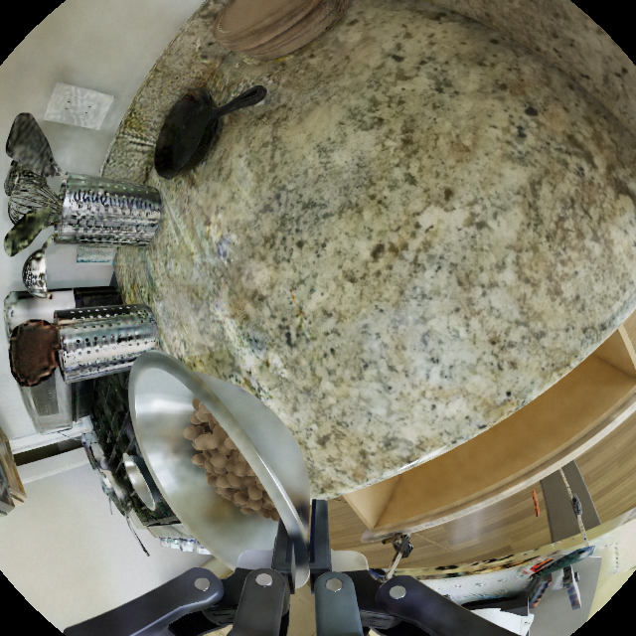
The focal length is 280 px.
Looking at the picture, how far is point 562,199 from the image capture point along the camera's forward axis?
0.481ft

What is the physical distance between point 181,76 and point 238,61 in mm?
102

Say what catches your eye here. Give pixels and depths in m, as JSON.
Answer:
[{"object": "small black pan", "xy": [188, 114], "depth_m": 0.359}, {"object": "small brown ball", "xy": [253, 499], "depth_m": 0.127}, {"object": "dark brown utensil", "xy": [41, 351], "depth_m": 0.257}, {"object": "silver utensil canister", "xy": [105, 349], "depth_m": 0.428}]

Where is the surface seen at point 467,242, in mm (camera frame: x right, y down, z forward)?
(118, -59, 194)

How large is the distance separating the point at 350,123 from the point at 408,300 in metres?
0.184

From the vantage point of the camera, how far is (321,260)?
262 mm

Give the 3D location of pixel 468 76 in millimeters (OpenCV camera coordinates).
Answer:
(141, -226, 164)

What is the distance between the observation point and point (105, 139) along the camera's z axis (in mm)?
329

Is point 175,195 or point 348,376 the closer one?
point 348,376

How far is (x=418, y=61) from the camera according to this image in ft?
0.602

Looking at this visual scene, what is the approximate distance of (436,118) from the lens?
0.189m

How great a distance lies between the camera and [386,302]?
23.4 centimetres

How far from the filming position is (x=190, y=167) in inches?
13.48

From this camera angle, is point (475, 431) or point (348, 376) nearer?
point (475, 431)

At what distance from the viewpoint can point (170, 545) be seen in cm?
59.6

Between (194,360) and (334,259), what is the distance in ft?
0.865

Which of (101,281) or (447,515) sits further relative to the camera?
(101,281)

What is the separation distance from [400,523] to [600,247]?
0.576 metres
